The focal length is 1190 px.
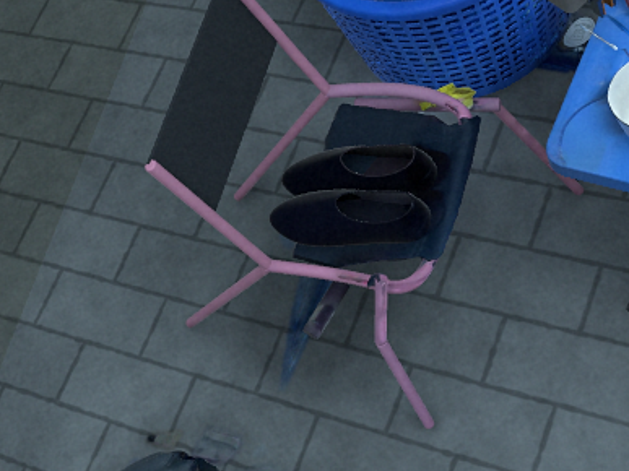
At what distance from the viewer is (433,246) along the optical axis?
1.717 metres

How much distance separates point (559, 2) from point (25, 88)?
1528 mm

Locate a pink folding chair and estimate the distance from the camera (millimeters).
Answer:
[181,142], 1629 millimeters

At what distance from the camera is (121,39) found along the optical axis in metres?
2.606

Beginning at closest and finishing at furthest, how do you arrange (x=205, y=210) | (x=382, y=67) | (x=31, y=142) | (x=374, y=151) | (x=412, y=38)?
1. (x=205, y=210)
2. (x=374, y=151)
3. (x=412, y=38)
4. (x=382, y=67)
5. (x=31, y=142)

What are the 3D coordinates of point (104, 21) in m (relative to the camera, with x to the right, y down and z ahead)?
(-0.469, -0.478, 2.647)

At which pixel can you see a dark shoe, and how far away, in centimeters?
(301, 216), 178.5 centimeters

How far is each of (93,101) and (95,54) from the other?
0.419ft

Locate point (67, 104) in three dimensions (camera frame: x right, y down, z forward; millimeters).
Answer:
(-536, -284, 2570)

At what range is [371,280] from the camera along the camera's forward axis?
1706mm

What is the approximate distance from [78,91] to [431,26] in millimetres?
906

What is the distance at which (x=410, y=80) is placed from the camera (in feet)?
7.314

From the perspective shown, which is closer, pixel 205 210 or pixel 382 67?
pixel 205 210

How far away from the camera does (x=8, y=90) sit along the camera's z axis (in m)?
2.649

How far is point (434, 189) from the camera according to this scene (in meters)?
1.758

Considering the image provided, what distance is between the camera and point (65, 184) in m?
2.469

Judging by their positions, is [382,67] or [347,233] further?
[382,67]

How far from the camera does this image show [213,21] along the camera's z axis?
167.2cm

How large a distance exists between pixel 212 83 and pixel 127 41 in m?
0.981
